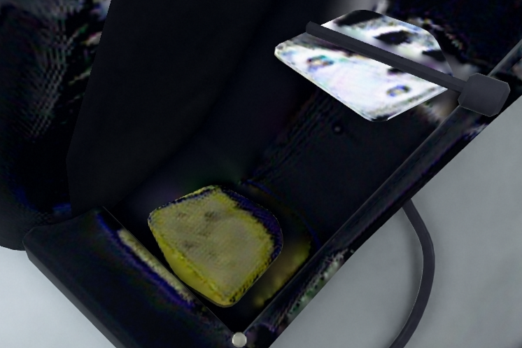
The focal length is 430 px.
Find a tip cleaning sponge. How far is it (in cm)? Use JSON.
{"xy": [211, 245], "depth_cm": 13.0}
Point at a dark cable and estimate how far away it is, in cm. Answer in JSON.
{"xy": [422, 293], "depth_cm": 16.3}
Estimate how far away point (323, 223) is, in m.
0.137
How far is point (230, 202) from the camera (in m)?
0.134
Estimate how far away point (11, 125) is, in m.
0.092
